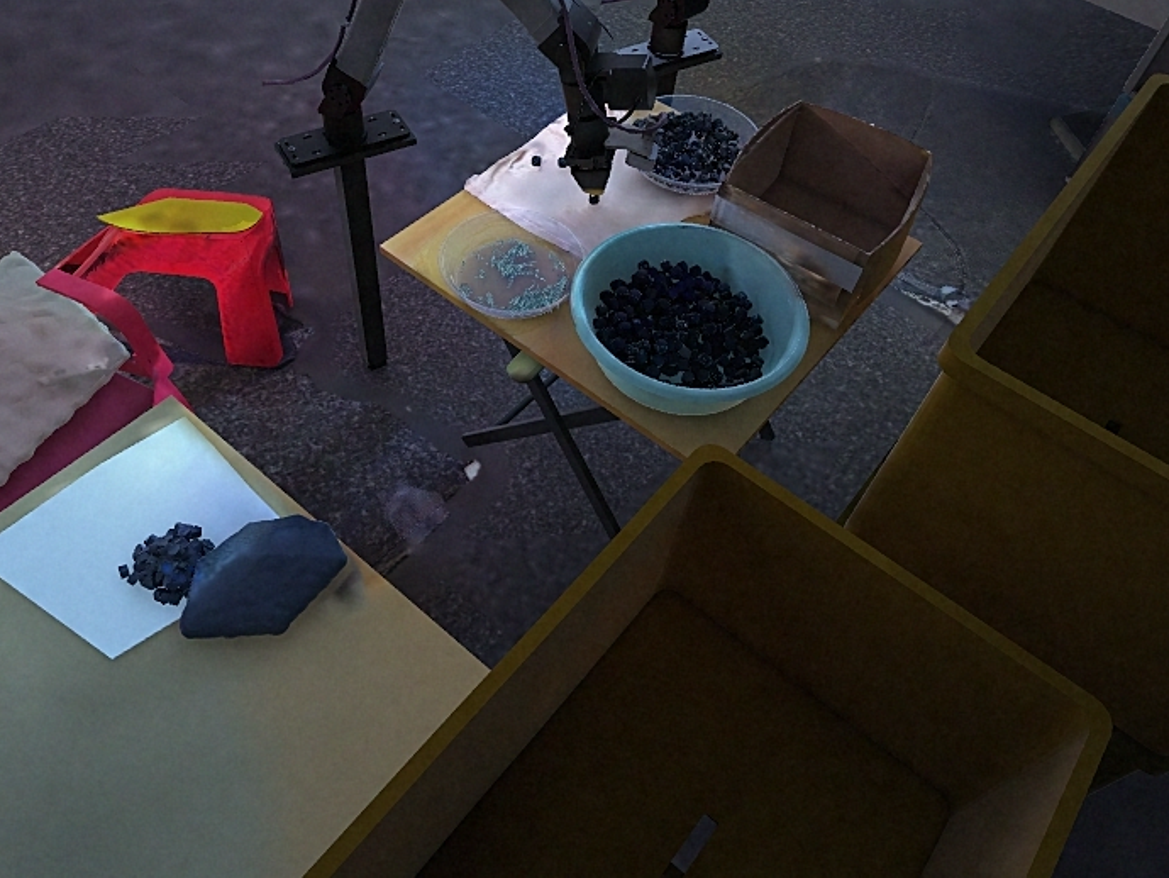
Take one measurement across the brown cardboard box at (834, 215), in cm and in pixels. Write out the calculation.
Physical size: about 26.5 cm
Endpoints: (733, 161), (901, 251)
Size in the image = sqrt((901 - 733)^2 + (251 - 161)^2) = 191 px
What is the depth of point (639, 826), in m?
1.097
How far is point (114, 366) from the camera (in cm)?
141.2
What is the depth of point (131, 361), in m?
1.447
